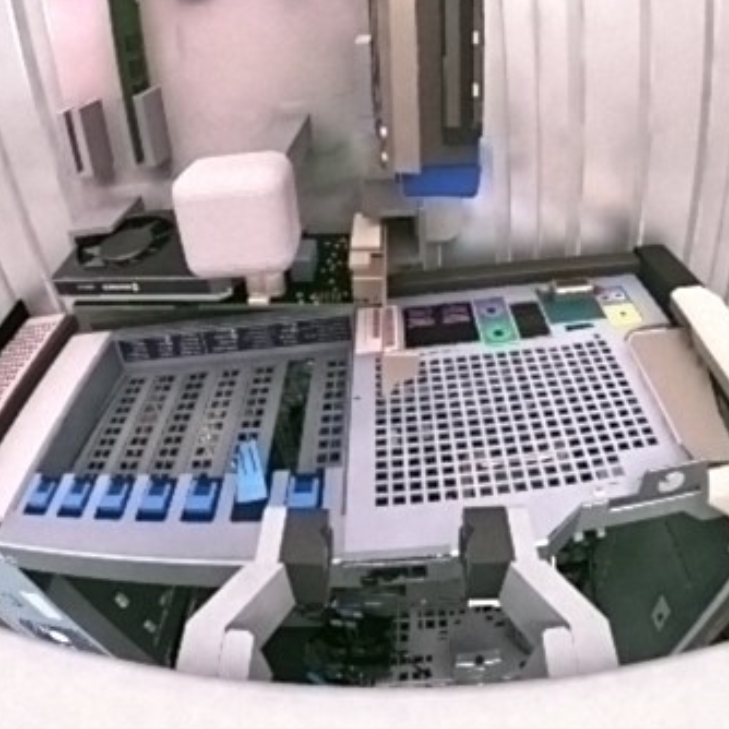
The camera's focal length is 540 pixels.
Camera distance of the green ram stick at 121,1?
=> 7.1 inches
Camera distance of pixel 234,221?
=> 5.0 inches
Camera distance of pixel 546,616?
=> 3.8 inches
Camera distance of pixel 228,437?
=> 9.9 inches
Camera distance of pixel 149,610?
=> 11.8 inches
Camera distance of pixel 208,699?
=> 2.9 inches
